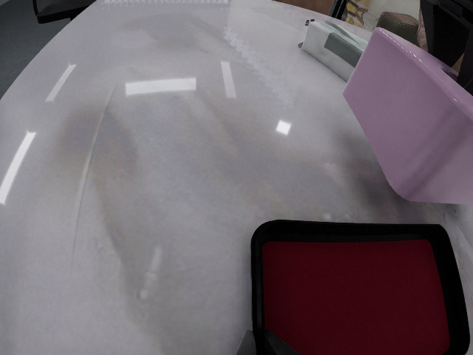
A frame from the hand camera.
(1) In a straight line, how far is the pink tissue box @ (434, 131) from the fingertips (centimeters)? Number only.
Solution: 12.6
